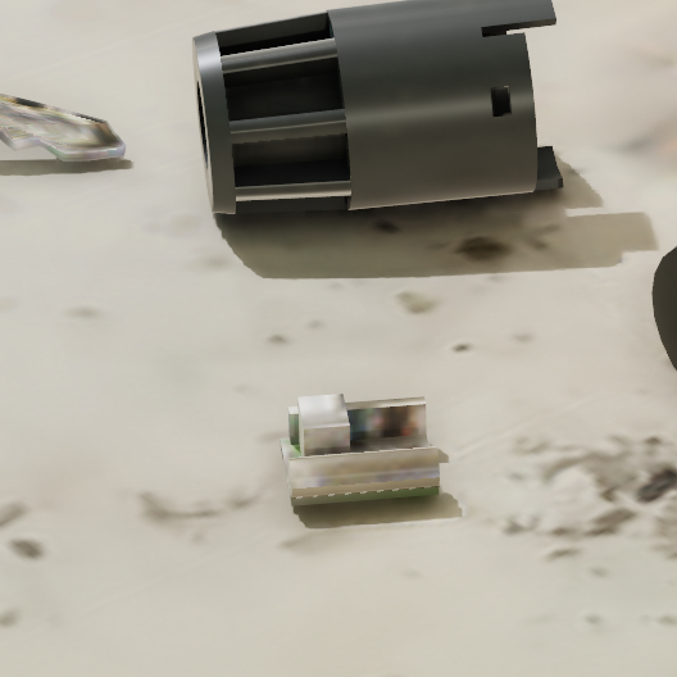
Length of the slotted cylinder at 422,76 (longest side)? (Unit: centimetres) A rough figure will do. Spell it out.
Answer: Four centimetres.
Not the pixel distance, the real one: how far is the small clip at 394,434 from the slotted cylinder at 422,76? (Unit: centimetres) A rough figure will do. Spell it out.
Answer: Five centimetres.
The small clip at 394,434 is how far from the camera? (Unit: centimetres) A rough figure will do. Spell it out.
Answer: Fifty-one centimetres.
